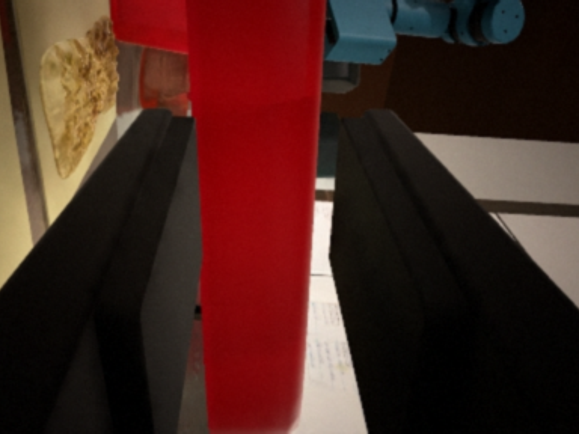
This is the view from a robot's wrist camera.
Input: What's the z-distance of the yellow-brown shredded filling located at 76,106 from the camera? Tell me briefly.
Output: Somewhere near 38.1 centimeters.
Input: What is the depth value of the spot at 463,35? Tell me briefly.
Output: Estimated at 74.2 centimeters.
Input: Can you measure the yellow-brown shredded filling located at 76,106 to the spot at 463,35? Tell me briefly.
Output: Just about 55.3 centimeters.
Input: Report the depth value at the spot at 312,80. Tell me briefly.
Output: The spot at 312,80 sits about 8.2 centimeters away.
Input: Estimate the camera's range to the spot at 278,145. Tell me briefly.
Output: About 8.6 centimeters.
